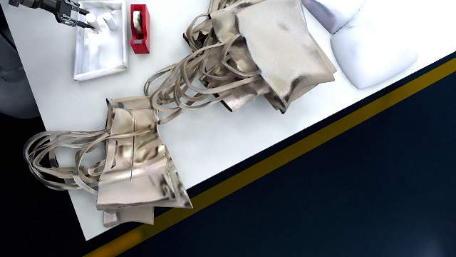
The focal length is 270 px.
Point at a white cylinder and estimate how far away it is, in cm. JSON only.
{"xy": [92, 19], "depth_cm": 98.3}
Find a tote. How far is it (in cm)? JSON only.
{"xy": [223, 28], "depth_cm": 101.8}
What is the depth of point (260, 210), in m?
1.743
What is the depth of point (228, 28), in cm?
102.4
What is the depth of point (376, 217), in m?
1.778
